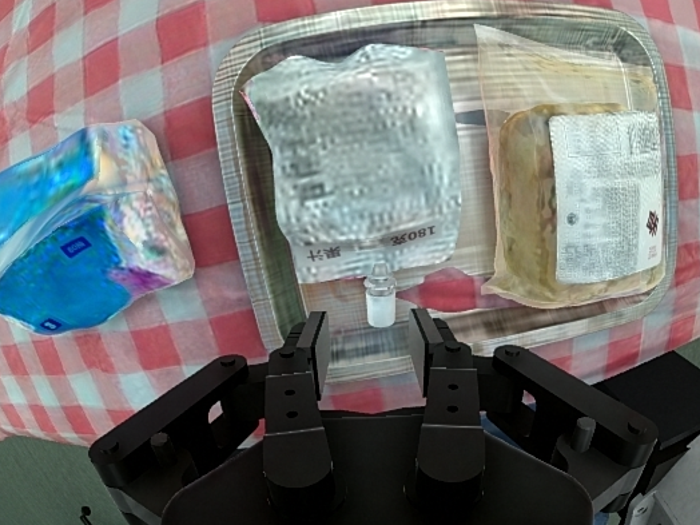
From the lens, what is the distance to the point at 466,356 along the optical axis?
0.105 meters

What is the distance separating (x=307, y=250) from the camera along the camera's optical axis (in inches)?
6.75

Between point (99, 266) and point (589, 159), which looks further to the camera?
point (99, 266)

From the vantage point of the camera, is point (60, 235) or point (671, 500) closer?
point (60, 235)

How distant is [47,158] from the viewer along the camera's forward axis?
0.437 feet

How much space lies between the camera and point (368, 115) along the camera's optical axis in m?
0.151

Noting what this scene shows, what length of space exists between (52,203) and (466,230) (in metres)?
0.206

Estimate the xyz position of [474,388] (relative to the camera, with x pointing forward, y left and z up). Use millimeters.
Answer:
(79, -29, -30)

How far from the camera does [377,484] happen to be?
6.0cm

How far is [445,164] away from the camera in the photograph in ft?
0.508

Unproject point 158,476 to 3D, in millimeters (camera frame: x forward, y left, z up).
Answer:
(67, 45, -49)

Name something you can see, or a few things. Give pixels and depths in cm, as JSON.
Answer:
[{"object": "blue plastic package", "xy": [60, 250], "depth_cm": 14.4}]

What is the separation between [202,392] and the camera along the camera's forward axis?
3.59 inches

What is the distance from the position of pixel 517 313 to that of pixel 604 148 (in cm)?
10.5

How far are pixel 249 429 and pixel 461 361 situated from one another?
0.070m

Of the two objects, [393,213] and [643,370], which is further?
[643,370]

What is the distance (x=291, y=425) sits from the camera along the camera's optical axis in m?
0.070

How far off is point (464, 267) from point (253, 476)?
0.157 meters
